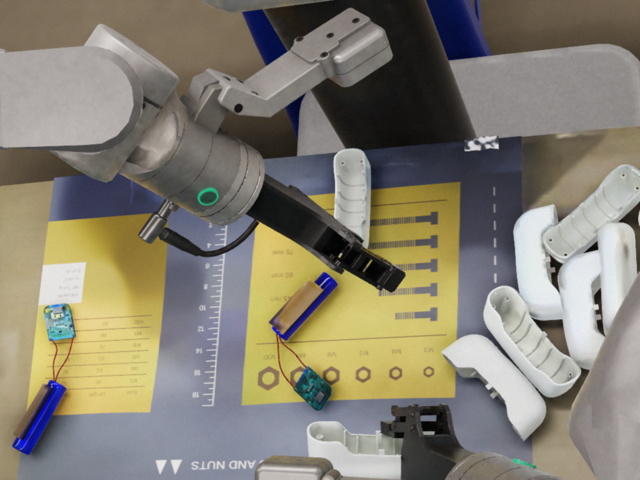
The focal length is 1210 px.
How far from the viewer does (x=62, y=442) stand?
107.5cm

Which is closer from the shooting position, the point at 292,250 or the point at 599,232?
the point at 599,232

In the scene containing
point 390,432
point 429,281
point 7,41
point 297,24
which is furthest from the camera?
point 7,41

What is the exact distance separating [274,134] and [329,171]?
93.4 centimetres

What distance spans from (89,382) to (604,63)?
0.858 m

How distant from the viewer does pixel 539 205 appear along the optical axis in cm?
103.1

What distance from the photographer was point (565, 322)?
0.962 meters

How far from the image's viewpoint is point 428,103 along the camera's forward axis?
1120mm

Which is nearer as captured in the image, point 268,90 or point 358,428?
point 268,90

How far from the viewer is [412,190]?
1070 millimetres

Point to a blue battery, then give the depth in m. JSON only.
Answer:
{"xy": [39, 414], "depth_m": 1.071}

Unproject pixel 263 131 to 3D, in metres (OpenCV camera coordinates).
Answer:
(-0.095, -0.182, 2.032)

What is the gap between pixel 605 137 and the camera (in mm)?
1038

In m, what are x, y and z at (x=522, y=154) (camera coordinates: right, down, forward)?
(0.176, -0.074, 1.053)

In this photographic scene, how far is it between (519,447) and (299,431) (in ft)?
0.604

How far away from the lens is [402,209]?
1066 millimetres

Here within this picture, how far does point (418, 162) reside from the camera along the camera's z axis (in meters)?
1.079

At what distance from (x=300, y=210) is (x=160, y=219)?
9.6 centimetres

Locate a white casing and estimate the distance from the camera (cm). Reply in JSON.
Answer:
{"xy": [585, 217], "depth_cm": 100.8}
